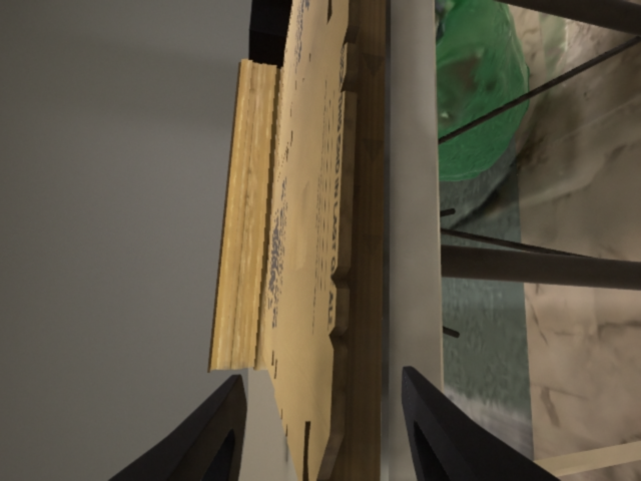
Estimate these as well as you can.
What depth would a depth sensor at the camera report for the spot at pixel 312,387? Use a full sentence.

The camera is separated from the spot at pixel 312,387 by 131 millimetres.

How far back is the spot at pixel 361,182 relative to the spot at pixel 335,302, as seen by the camera? Use a full sentence.

The distance from the camera to the spot at pixel 361,182 exceeds that to the spot at pixel 335,302 by 48 millimetres.

Okay, the spot at pixel 464,174 versus the spot at pixel 365,255: which one's closer to the camera? Use a full sentence.

When the spot at pixel 464,174 and the spot at pixel 365,255 are compared by distance to the camera, the closer is the spot at pixel 365,255.

Please report the distance between the lens and the spot at pixel 369,153. Use a full sentence.

Along the camera's viewing axis, the spot at pixel 369,153 is 161 millimetres out.

I'm wondering how far the spot at pixel 312,387 is from the spot at pixel 335,302. Use a full sentence.

The spot at pixel 312,387 lies at a distance from the spot at pixel 335,302 of about 42 millimetres.

Tell me the distance from the viewpoint to the spot at pixel 308,334. Use a full sentence.

Looking through the camera, the spot at pixel 308,334 is about 148 millimetres away.

